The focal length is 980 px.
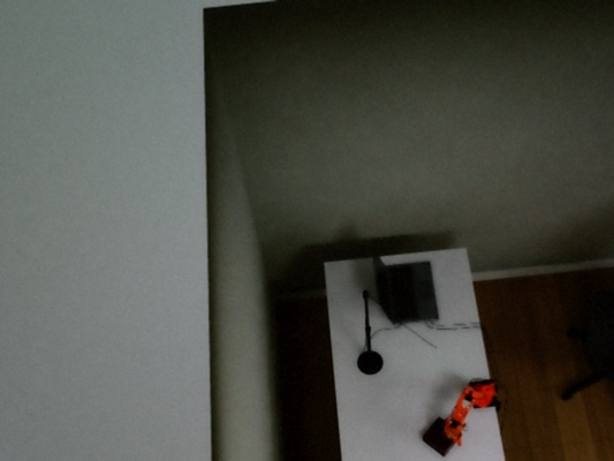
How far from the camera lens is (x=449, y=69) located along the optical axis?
4.007m

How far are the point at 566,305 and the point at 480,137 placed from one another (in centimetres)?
144.4

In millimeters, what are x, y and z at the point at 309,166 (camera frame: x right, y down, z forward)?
(11, -293, 4508)

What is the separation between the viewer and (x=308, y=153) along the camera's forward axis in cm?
442.5

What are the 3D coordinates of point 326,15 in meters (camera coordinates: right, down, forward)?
(0.074, -0.809, 3.700)

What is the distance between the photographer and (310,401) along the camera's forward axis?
17.139ft

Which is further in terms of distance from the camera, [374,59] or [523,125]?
[523,125]

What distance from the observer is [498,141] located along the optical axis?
444.2cm

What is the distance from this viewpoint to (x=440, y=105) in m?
4.198

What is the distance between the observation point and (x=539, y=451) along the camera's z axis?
4.978m

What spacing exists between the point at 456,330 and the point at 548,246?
3.315ft

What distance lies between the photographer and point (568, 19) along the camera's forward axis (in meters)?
3.802

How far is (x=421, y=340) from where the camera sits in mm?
4548

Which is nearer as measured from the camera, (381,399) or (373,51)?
(373,51)

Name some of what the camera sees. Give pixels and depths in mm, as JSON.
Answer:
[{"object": "laptop", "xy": [400, 280], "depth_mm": 4709}, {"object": "dark red box", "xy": [445, 444], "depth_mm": 4275}]

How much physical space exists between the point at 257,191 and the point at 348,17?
118.8 cm

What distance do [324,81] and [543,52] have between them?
0.894 m

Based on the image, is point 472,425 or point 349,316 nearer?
point 472,425
